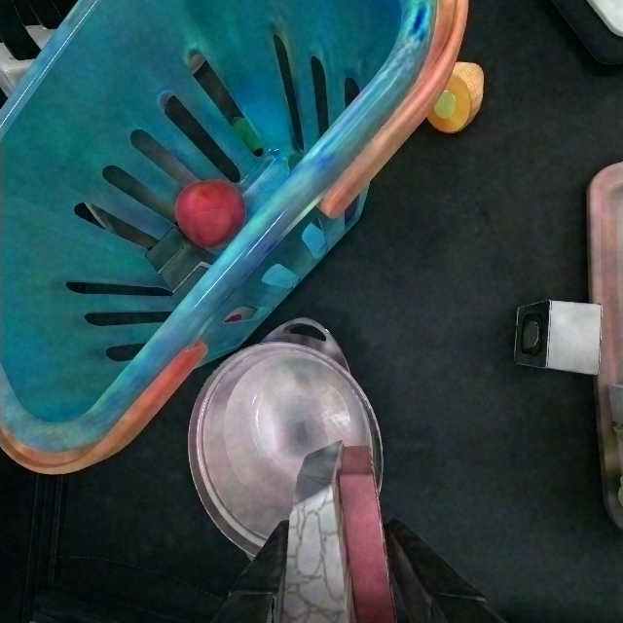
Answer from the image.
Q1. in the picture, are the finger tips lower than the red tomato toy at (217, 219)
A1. Yes.

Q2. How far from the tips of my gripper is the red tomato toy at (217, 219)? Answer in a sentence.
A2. Right now, the red tomato toy at (217, 219) is 20.4cm from the gripper tips.

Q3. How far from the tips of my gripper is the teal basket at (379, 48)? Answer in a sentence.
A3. Right now, the teal basket at (379, 48) is 18.9cm from the gripper tips.

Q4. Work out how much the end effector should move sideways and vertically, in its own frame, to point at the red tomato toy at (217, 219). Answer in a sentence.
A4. Aligning the claw with the red tomato toy at (217, 219) in the gripper's own frame takes 8.4cm left and 12.8cm up.

